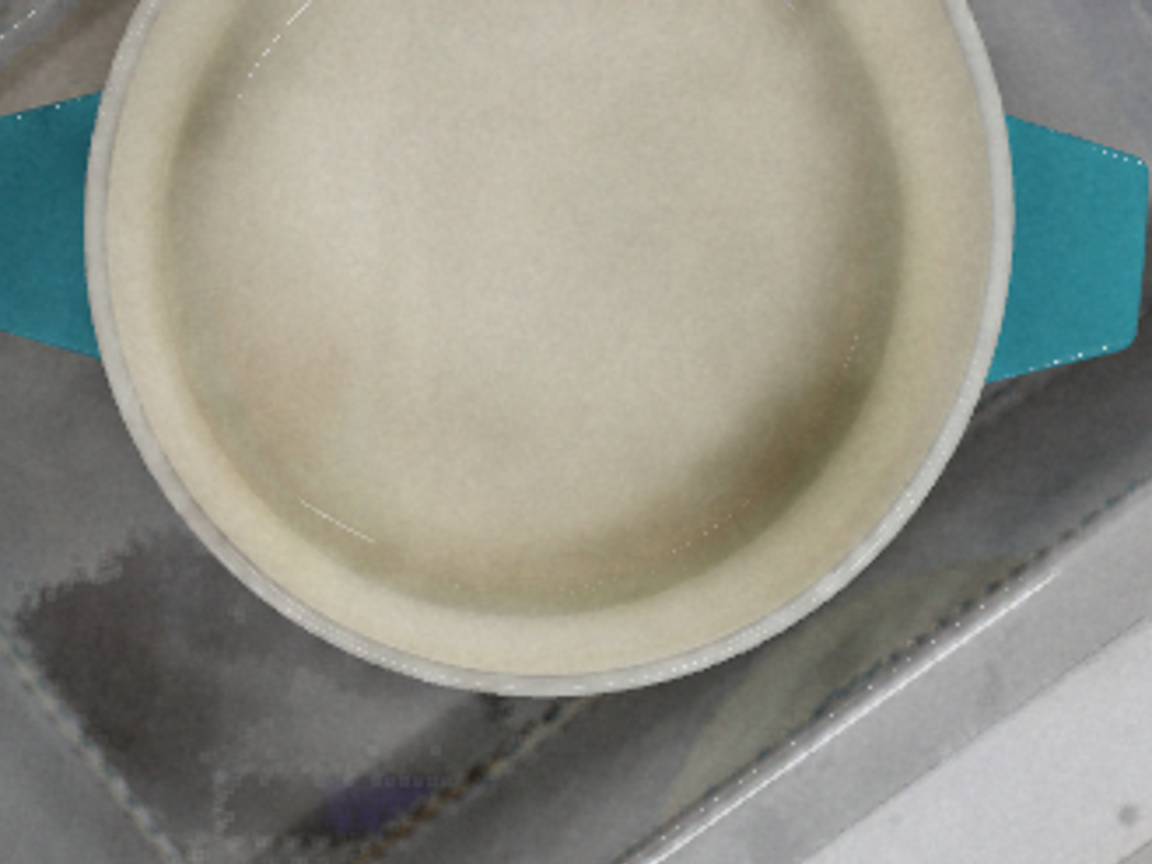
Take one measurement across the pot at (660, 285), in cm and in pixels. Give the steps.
Real span ≈ 14.3 cm
Opposite edges: (60, 348), (1126, 348)
Apparent span = 1126 - 60 = 1066 px
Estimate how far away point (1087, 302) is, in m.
0.306
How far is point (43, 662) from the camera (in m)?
0.372
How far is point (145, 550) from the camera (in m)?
0.369
